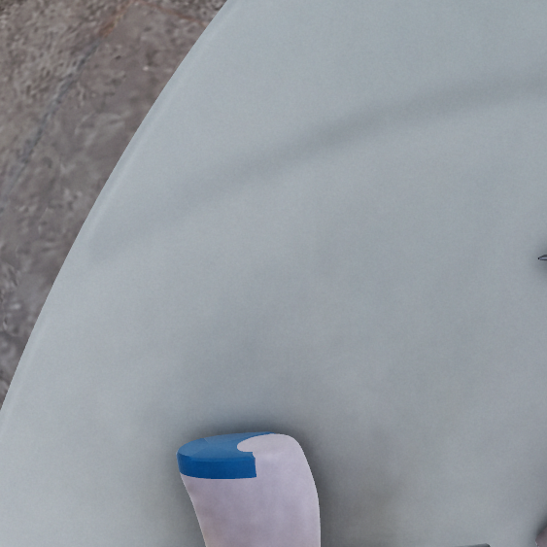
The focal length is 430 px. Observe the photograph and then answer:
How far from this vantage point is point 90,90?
62.2 cm

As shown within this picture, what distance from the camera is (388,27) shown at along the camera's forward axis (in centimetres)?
14.8

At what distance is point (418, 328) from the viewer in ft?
0.472

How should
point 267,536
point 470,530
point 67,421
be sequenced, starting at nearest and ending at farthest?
point 267,536 < point 470,530 < point 67,421

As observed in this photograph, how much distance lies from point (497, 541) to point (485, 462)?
3.9cm

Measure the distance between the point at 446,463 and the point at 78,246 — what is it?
0.544ft

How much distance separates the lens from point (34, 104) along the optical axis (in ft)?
2.044

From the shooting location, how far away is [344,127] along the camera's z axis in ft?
0.490

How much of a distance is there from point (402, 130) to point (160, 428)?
143 millimetres

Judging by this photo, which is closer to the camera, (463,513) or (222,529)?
(222,529)

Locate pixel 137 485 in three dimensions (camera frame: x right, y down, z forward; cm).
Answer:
(-5.5, 8.6, 15.4)

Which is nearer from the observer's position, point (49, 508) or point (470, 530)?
point (470, 530)

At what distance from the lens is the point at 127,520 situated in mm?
154

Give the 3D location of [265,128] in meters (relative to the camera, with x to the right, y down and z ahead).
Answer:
(-0.002, -0.053, 0.153)

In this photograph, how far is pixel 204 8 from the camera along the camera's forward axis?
616 mm

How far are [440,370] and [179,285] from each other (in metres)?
0.099

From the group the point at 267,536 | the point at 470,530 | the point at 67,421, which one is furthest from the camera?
the point at 67,421

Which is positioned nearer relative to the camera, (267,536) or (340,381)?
(267,536)

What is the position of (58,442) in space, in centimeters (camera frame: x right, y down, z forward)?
(-9.2, 7.1, 15.9)

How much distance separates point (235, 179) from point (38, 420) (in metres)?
0.132

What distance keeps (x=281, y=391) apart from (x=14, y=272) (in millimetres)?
653

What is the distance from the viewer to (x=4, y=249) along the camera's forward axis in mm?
631

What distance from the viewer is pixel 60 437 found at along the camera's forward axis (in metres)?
0.159
